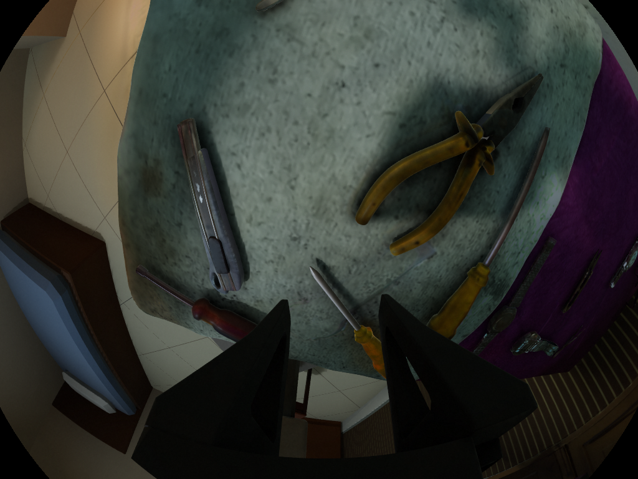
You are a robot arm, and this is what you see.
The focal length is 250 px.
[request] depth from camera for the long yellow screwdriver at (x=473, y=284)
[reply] 158 millimeters
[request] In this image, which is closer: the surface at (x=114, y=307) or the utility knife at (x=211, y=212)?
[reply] the utility knife at (x=211, y=212)
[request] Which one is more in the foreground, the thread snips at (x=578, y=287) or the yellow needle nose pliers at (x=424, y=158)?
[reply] the yellow needle nose pliers
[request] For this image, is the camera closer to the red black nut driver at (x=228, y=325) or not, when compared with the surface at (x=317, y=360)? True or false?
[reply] true
